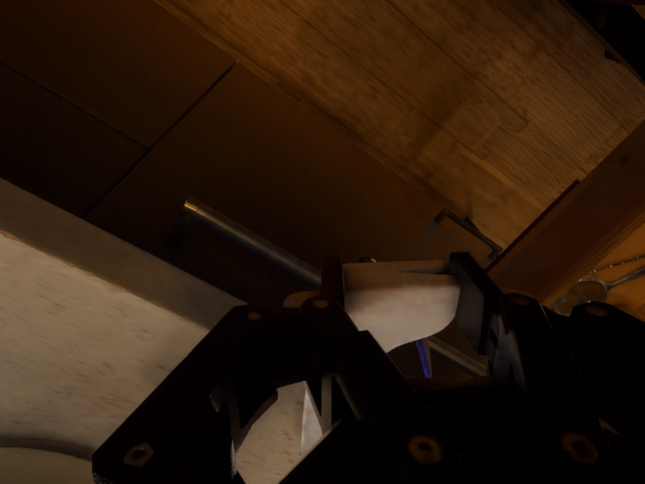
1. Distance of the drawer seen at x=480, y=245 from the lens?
100.7 cm
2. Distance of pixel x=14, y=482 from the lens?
22.3 cm
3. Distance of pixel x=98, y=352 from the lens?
22.2 cm
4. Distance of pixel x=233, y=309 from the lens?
12.0 cm
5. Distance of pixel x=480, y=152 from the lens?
114.0 cm
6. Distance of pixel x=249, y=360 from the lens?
11.7 cm
